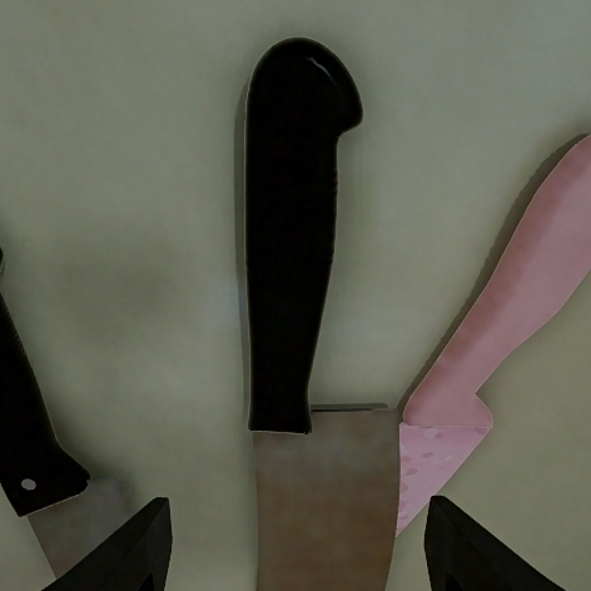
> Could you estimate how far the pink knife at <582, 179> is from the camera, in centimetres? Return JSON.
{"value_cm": 14.5}
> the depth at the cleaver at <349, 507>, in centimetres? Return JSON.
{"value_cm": 20.9}
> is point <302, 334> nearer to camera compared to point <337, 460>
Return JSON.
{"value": true}
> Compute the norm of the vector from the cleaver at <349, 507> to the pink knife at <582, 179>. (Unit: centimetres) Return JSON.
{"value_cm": 15.3}
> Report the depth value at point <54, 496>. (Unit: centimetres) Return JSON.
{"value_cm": 19.7}
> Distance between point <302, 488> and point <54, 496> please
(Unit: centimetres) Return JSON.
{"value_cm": 10.0}
